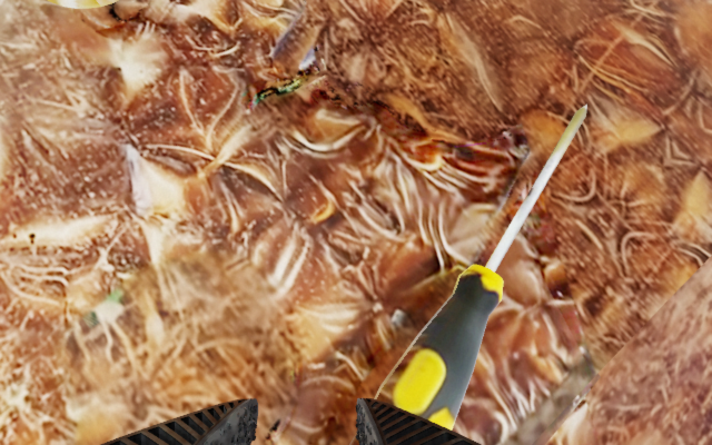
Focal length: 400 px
From the camera, how far is point x=140, y=435? Give it in centimetres. Answer in a sentence.
Answer:
The depth is 8.9 centimeters.
Point x=387, y=394 is how far from the camera? Give it in centimetres. Answer in a sentence.
Answer:
The camera is 14.9 centimeters from point x=387, y=394.
Compared to point x=497, y=286, how much farther from the lens is point x=117, y=0? Give it in centimetres. Answer in a sentence.
Answer:
My estimate is 3.0 centimeters.
is the camera less than 30 centimeters away from point x=359, y=434
Answer:
Yep
